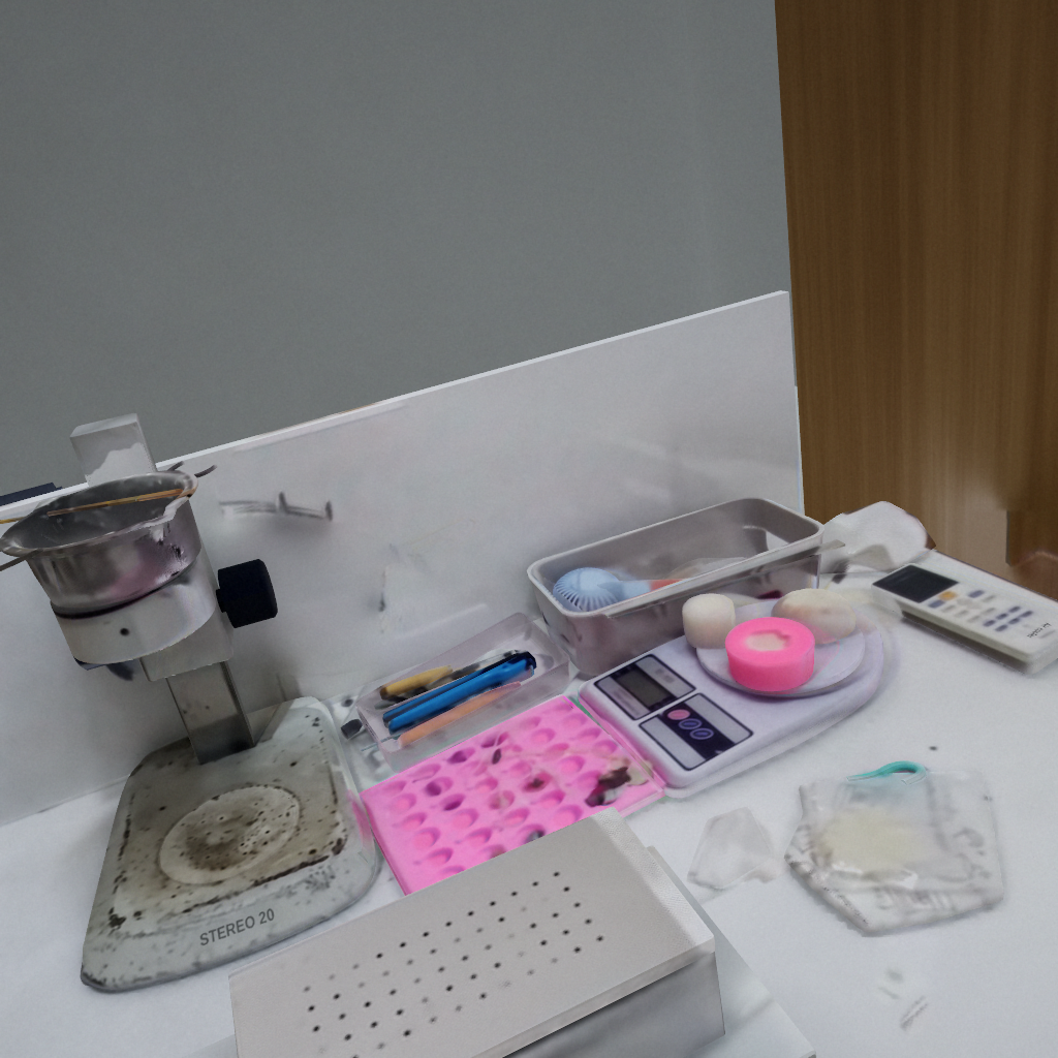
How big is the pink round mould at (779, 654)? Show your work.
True size ≈ 6.1 cm
Opposite edges: (727, 654), (813, 654)
Size in the image = 813 − 727 = 86 px
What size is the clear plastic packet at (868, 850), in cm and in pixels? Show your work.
True size ≈ 12.4 cm
Opposite edges: (790, 866), (993, 825)
Size in the image = √((993 − 790)² + (866 − 825)²) = 207 px
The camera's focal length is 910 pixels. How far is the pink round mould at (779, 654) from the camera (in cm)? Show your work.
Depth = focal length × true size ÷ size in the image = 910 × 6.1 ÷ 86 = 64.5 cm
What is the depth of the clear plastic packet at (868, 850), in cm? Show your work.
Depth = focal length × true size ÷ size in the image = 910 × 12.4 ÷ 207 = 54.5 cm
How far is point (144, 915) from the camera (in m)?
0.576
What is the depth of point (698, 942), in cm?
33.9
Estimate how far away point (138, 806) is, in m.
0.681
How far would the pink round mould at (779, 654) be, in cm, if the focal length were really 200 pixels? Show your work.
Depth = focal length × true size ÷ size in the image = 200 × 6.1 ÷ 86 = 14.2 cm
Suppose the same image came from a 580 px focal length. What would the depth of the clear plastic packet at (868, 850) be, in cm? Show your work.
Depth = focal length × true size ÷ size in the image = 580 × 12.4 ÷ 207 = 34.7 cm
